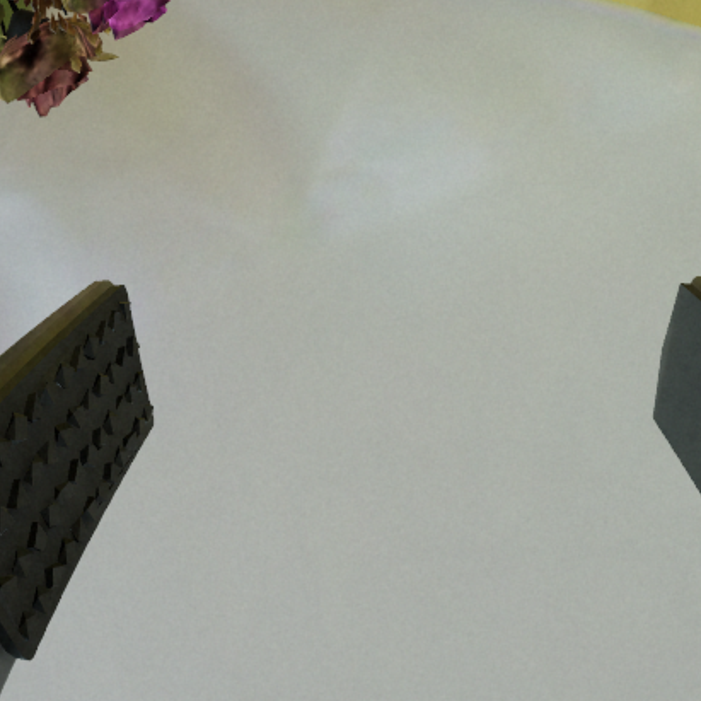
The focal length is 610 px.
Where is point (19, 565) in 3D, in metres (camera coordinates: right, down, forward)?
(-0.036, 0.021, 0.055)

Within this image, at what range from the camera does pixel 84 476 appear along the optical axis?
72mm

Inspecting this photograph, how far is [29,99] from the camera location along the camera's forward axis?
0.568 feet

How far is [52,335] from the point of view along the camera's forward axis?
71 millimetres

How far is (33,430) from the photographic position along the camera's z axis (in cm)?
6.3

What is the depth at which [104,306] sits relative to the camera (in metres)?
0.082

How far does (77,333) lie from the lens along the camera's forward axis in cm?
7.4

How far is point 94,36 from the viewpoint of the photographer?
166 mm

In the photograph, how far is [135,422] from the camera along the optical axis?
0.090 m

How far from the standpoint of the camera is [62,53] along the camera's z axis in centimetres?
16.1

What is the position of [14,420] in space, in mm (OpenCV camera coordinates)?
(-36, 6, 58)
